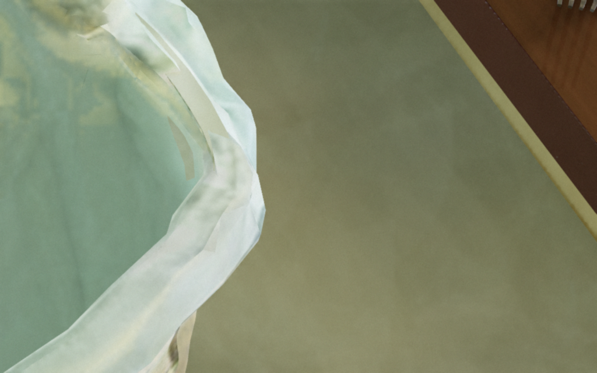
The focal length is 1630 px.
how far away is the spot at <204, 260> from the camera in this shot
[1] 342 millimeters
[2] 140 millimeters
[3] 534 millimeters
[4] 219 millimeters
[3] 534 millimeters
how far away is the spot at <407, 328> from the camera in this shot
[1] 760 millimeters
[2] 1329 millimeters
[1] 760 millimeters
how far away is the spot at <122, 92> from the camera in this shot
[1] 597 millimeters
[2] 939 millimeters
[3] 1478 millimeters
[1] 597 millimeters
